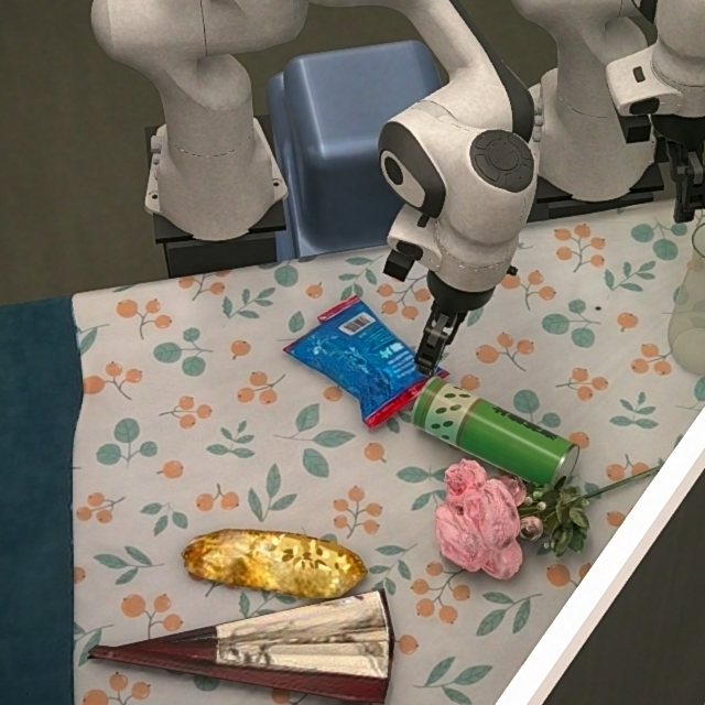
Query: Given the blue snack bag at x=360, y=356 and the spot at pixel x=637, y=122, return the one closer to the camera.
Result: The spot at pixel x=637, y=122
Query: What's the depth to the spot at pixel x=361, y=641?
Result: About 2.36m
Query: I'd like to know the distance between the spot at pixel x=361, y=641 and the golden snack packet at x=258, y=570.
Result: About 0.15m
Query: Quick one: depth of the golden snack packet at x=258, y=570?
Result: About 2.40m
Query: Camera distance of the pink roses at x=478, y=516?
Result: About 2.35m
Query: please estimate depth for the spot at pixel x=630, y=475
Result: About 2.51m
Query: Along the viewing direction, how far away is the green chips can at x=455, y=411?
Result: About 2.49m
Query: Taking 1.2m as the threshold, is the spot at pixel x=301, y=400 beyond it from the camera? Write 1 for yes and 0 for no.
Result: 1
